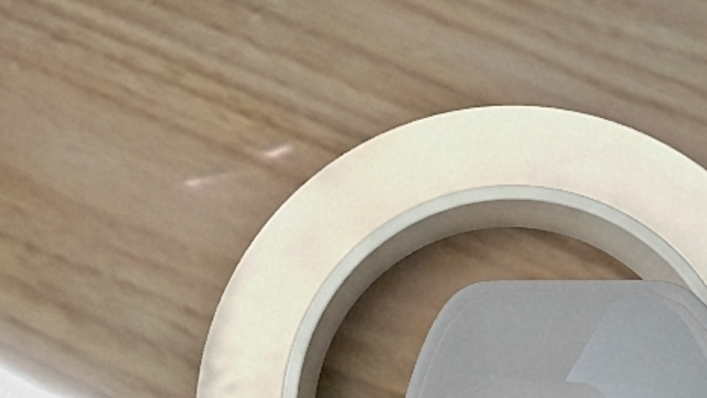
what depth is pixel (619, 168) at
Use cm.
Pixel (619, 168) sits about 21.9 centimetres away.
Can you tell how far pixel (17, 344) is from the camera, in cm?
It's 24.7 centimetres away.
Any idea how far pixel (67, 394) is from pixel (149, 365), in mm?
About 17 millimetres.
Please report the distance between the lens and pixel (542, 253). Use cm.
Around 24.1 centimetres.
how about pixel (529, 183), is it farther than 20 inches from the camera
No.
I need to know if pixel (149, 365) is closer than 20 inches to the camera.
Yes.
